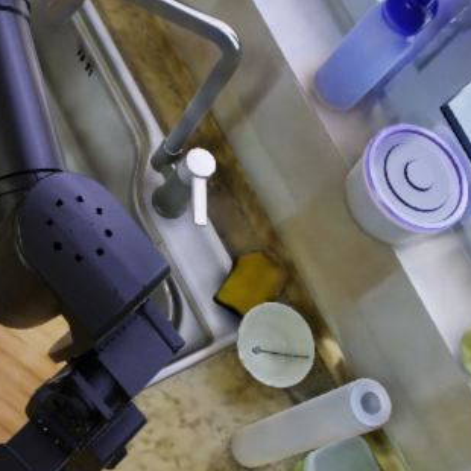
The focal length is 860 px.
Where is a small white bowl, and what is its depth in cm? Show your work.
Location: (272, 336)
Edge pixels: (275, 302), (275, 387)
Span in pixels = 387 − 302 = 85 px
Real span ≈ 11.5 cm
Depth = focal length × real span / span in pixels = 860 × 11.5 / 85 = 116.4 cm
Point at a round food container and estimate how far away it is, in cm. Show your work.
Location: (400, 177)
Edge pixels: (374, 239), (441, 139)
Span in pixels = √((441 − 374)² + (239 − 139)²) = 120 px
Real span ≈ 14.2 cm
Depth = focal length × real span / span in pixels = 860 × 14.2 / 120 = 101.8 cm
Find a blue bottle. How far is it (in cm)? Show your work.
Location: (403, 11)
Edge pixels: (363, 16), (403, 56)
Span in pixels = √((403 − 363)² + (56 − 16)²) = 57 px
Real span ≈ 6.5 cm
Depth = focal length × real span / span in pixels = 860 × 6.5 / 57 = 98.1 cm
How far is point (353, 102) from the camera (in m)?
1.079
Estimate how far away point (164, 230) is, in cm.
121.0
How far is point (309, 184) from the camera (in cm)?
114.8
